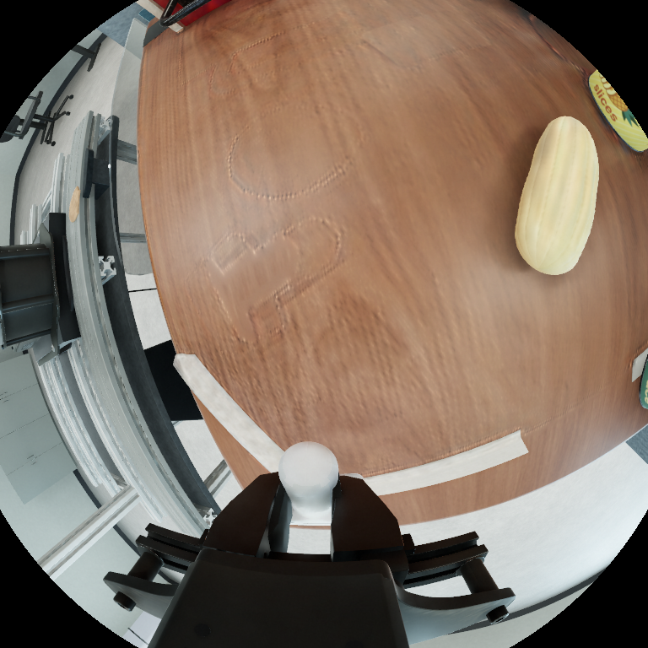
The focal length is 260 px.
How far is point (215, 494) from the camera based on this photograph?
0.268m

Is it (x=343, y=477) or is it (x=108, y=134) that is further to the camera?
(x=108, y=134)

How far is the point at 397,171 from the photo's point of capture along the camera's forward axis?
0.099 m

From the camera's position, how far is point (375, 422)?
12.5 centimetres

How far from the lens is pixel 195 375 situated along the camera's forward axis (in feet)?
0.482

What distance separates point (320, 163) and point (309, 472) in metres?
0.126

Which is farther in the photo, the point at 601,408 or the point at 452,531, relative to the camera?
the point at 452,531

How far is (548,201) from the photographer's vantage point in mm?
61

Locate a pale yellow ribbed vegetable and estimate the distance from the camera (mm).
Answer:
(558,230), 60 mm

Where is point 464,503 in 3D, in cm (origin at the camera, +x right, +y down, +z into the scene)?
(9.3, 11.9, 12.3)

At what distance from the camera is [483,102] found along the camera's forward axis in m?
0.078

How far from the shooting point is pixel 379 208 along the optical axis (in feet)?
0.344

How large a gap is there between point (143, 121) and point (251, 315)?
18.9cm

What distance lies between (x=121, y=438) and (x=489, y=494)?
1.028 ft

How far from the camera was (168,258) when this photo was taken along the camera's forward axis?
0.136m

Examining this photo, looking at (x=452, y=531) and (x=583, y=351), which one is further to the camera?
(x=452, y=531)

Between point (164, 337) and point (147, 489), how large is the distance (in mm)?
942

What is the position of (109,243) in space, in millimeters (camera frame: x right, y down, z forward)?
(-214, -80, 185)
